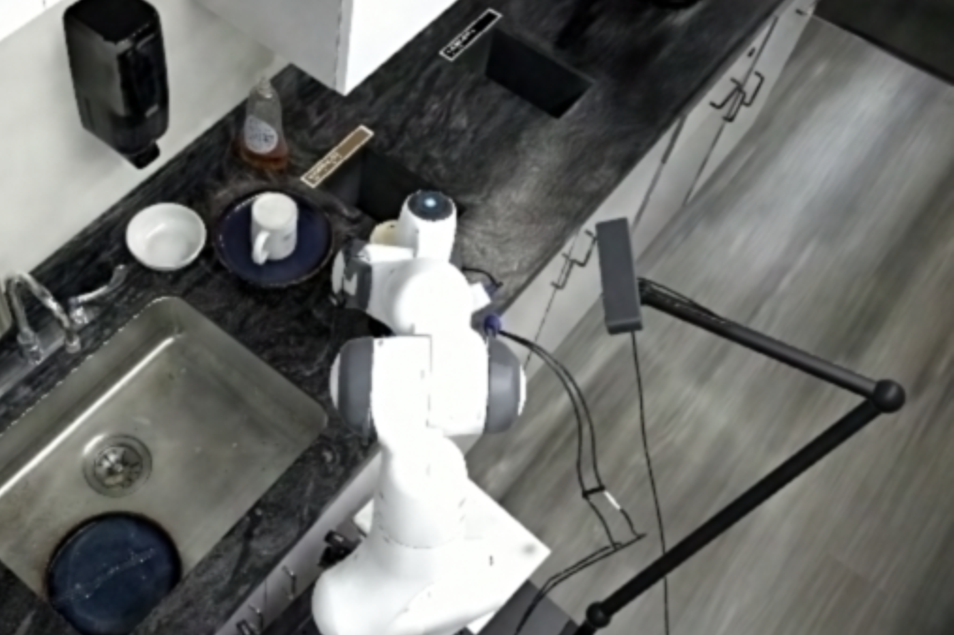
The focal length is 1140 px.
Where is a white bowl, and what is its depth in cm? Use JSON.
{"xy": [171, 230], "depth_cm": 208.2}
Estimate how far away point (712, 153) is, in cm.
303.8
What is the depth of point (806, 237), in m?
3.307
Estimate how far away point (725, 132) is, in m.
3.014
